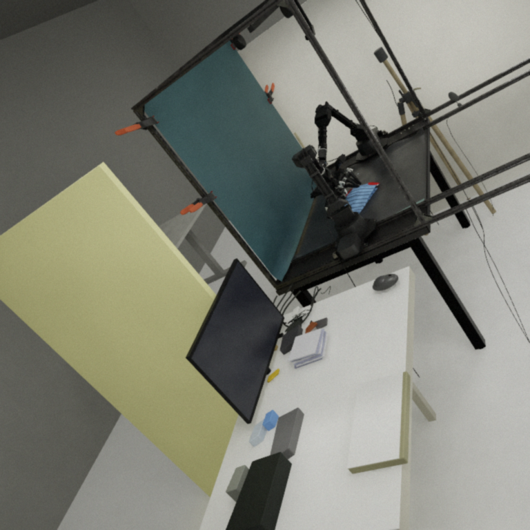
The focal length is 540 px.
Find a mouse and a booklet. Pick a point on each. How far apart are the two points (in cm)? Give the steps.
Mouse: at (384, 281), depth: about 200.7 cm
Booklet: at (309, 342), depth: about 200.1 cm
Difference across the image: about 35.8 cm
Depth difference = 200.7 - 200.1 = 0.6 cm
Distance = sqrt(difference across the image^2 + depth difference^2) = sqrt(35.8^2 + 0.6^2) = 35.8 cm
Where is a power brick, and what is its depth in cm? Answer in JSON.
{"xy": [286, 339], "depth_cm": 213.1}
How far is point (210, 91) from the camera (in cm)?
268.9
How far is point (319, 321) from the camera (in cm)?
213.2
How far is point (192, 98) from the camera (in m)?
2.520
